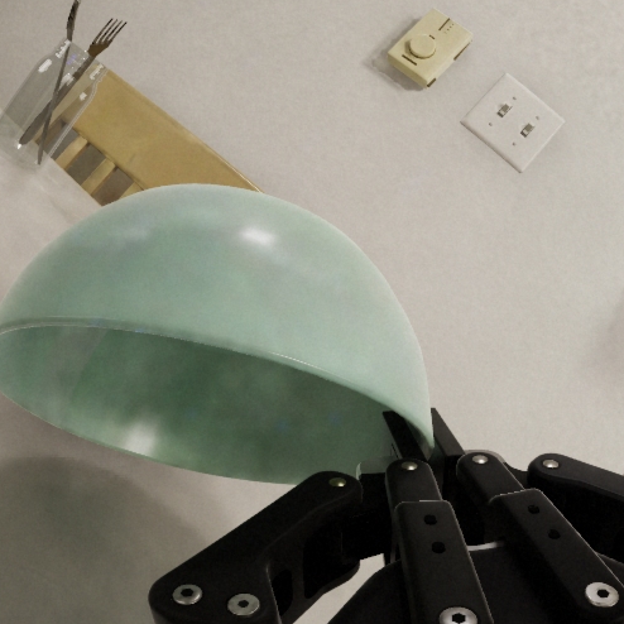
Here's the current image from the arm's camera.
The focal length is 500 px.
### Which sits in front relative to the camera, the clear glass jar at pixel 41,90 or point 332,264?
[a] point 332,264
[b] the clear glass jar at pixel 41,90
a

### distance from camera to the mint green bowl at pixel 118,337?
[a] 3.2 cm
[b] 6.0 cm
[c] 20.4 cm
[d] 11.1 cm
c

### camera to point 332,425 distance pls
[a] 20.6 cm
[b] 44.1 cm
a

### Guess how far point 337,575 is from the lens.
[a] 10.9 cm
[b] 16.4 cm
a

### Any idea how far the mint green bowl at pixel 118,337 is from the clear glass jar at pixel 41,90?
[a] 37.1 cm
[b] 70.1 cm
a

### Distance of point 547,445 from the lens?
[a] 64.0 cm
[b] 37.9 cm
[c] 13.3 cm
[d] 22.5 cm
a

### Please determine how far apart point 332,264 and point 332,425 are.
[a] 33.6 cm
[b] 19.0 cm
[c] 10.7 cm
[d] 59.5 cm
c

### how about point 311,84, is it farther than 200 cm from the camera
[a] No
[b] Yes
a

